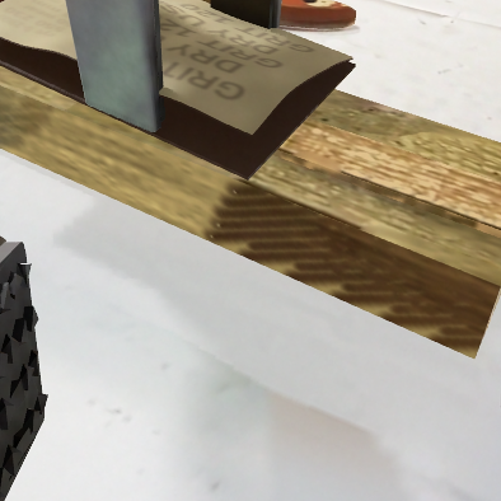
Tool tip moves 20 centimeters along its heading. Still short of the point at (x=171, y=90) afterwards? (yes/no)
no

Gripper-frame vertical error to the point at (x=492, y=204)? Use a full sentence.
In the gripper's own frame, the vertical correction needed to align with the point at (x=492, y=204) is 1.9 centimeters down.

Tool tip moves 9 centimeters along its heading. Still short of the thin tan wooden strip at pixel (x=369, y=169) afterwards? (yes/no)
yes

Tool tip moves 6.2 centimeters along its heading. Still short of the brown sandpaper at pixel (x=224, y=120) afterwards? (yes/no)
yes

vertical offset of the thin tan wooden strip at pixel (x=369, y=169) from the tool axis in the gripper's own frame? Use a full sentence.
The up/down offset of the thin tan wooden strip at pixel (x=369, y=169) from the tool axis, in gripper coordinates, is 1.1 centimeters down.

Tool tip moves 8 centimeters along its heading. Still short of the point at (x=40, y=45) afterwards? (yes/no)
yes

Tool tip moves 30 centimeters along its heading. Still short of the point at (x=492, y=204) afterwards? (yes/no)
no

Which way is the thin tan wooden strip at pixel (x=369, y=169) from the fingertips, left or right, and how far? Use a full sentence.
Measured left/right from the fingertips, the thin tan wooden strip at pixel (x=369, y=169) sits 3.7 centimeters to the right.

